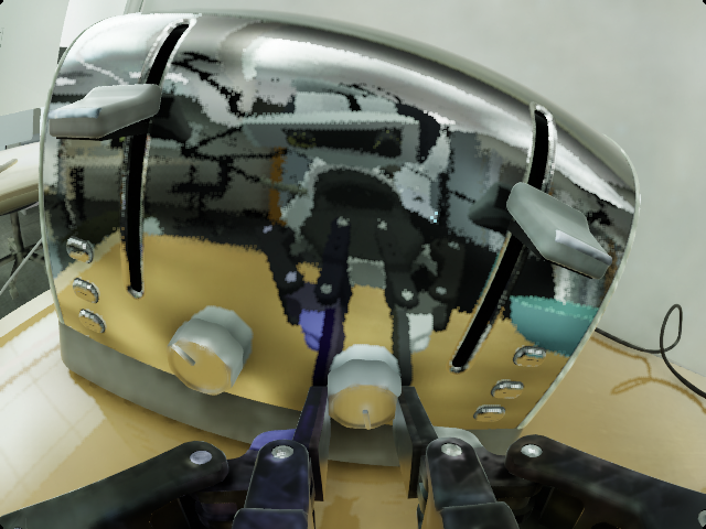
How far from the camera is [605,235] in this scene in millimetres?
84

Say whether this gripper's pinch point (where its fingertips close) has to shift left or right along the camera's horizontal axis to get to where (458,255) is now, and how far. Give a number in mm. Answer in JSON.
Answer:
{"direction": "right", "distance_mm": 27}

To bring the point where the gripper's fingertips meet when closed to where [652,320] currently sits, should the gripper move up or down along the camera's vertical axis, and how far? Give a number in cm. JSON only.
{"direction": "down", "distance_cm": 4.2}

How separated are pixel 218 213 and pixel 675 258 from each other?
0.591 m

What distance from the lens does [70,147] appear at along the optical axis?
0.224ft

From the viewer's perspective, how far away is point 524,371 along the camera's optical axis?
4.14 inches

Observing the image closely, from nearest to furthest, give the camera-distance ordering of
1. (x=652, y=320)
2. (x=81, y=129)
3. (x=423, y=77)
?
(x=81, y=129)
(x=423, y=77)
(x=652, y=320)

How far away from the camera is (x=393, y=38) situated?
0.246ft

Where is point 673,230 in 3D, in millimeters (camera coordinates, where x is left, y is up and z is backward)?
(-492, 52, -272)

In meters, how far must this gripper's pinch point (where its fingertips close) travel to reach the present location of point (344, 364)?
0.021

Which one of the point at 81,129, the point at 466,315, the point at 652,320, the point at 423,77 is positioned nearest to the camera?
the point at 81,129

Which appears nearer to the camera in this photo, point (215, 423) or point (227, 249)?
point (227, 249)

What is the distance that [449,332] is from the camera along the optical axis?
0.313 ft

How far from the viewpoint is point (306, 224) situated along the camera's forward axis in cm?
8.1

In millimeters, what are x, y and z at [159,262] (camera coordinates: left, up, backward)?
(64, 1, -85)

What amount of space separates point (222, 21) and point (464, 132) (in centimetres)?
8.2

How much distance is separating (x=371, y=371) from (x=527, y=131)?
0.299ft

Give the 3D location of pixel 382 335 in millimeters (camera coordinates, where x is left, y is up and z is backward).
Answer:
(-9, -23, -95)

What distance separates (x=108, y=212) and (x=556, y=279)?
156 millimetres

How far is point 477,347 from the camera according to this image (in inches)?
3.91

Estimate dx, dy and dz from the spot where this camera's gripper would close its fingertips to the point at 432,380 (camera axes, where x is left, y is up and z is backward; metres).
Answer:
(-0.026, 0.010, -0.002)

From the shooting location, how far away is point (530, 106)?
0.076 metres

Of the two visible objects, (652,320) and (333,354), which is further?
(652,320)

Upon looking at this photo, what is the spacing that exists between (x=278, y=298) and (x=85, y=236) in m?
0.080

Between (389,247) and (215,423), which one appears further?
(215,423)

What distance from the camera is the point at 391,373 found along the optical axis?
9.8 cm

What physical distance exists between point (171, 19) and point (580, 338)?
19.9cm
